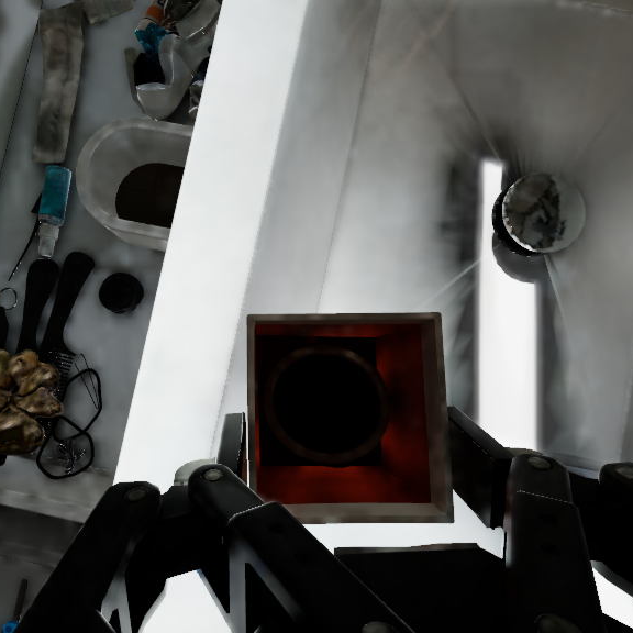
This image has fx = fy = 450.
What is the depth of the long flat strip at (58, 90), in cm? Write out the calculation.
Actual span ≈ 18.4 cm
Edges: (55, 162), (62, 5)
Span in pixels = √((62 - 55)² + (162 - 5)²) = 157 px
Distance from the camera = focal length · actual span / span in pixels = 450 · 18.4 / 157 = 52.7 cm
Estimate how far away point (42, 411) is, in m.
0.47
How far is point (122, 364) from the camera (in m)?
0.52
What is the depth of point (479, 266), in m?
0.39
